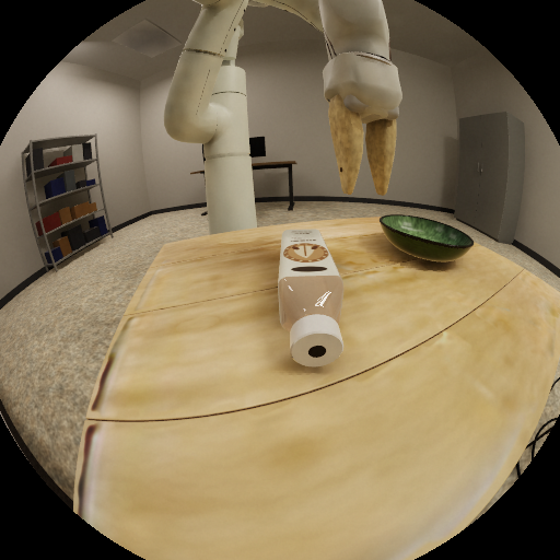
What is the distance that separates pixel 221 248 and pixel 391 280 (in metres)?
0.31

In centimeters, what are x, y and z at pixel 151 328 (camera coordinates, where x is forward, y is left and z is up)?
(20.4, 14.3, -5.4)

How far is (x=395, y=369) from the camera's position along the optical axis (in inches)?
5.79

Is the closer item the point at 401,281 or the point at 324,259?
the point at 324,259

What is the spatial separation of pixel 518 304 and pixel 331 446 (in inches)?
14.09

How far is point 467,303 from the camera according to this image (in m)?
0.21

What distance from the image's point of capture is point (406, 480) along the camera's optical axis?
6.9 cm

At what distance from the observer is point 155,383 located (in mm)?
143

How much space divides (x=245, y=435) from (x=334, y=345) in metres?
0.09

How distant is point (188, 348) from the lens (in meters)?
0.18

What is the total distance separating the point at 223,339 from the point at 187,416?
3.25 inches

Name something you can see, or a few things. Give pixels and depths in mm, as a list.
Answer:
- green bowl [443,248]: 263 mm
- bottle [313,273]: 177 mm

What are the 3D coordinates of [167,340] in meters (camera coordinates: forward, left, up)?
(0.189, 0.113, -0.061)

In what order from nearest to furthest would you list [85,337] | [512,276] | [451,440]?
[451,440], [512,276], [85,337]

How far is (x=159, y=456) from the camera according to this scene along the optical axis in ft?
0.29

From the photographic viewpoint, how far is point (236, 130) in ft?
1.72

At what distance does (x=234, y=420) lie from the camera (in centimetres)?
12.0

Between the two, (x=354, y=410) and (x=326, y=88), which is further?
(x=326, y=88)
